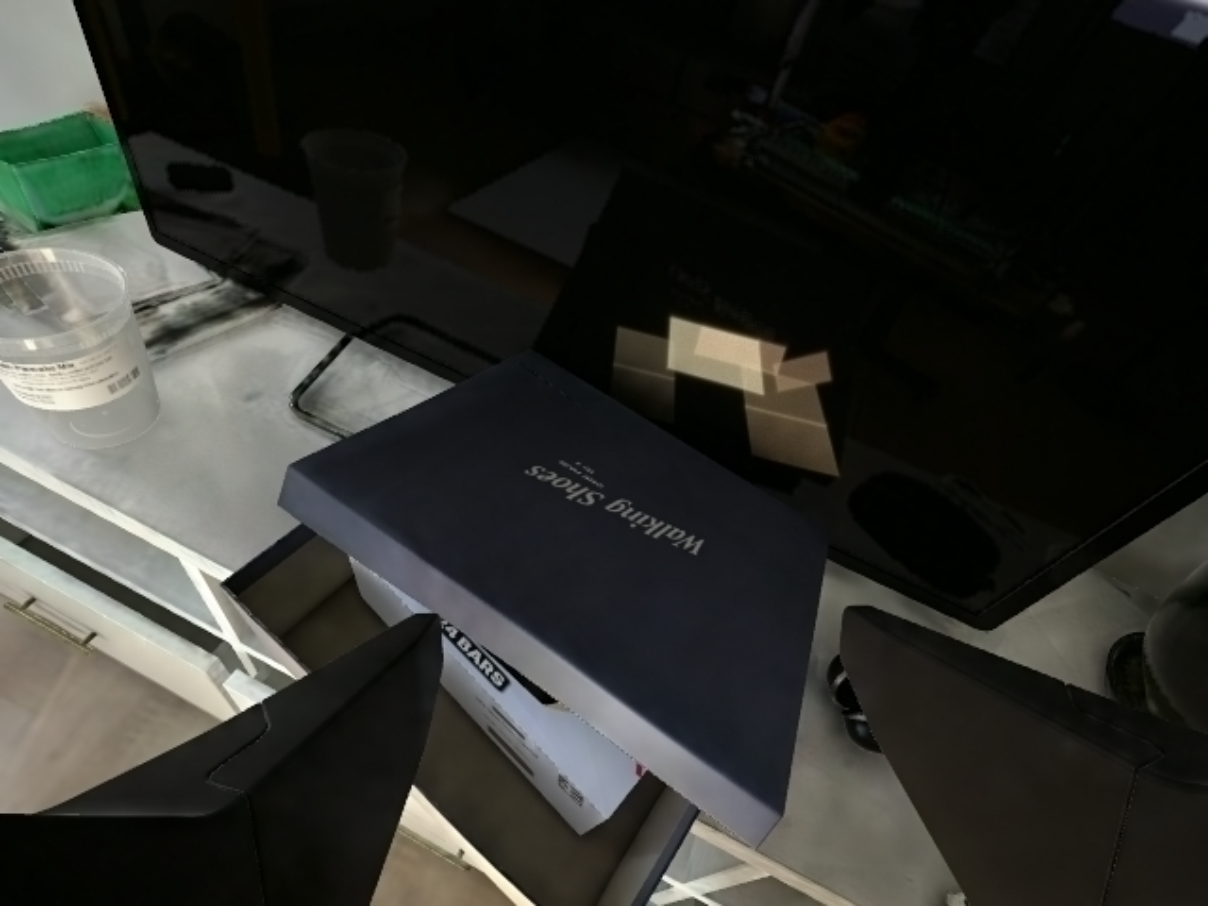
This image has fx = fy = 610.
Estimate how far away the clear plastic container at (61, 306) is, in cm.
50.7
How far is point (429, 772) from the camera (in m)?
0.432
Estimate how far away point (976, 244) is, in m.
0.372
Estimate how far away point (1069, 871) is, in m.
0.063
